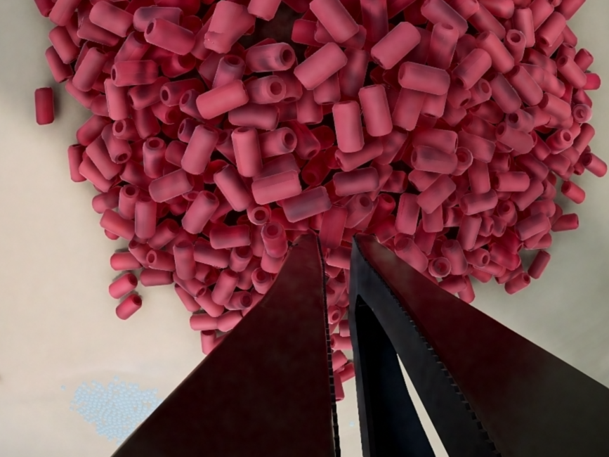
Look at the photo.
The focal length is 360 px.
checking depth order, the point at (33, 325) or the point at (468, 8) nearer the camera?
The point at (468, 8) is closest.
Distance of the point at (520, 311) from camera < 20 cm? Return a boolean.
true
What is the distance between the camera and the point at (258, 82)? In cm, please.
That's 6.8 cm.
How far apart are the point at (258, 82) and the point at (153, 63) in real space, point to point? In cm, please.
The distance is about 2.7 cm.
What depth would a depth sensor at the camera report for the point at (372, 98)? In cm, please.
It's roughly 6.9 cm from the lens.
